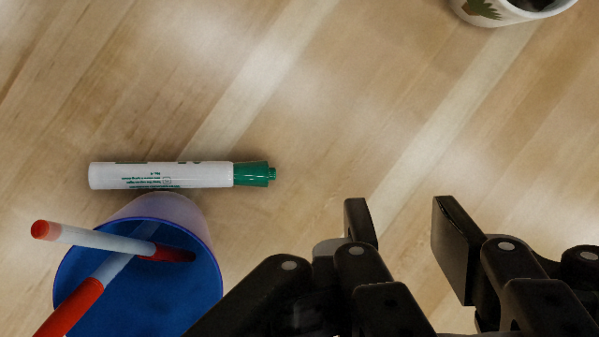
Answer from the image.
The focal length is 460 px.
Measured from the camera, the farther of the white marker at x=116, y=178 and the white pen at x=106, y=243 is the white marker.
In camera coordinates, the point at x=123, y=288 has a depth of 29 centimeters.
Comparing the point at x=41, y=318 with the point at x=582, y=277, the nearer to the camera is the point at x=582, y=277.
distance from the white marker at x=116, y=178 to the white pen at x=106, y=243 is roughly 8 centimeters
The point at x=132, y=312 is at a depth of 28 centimeters.
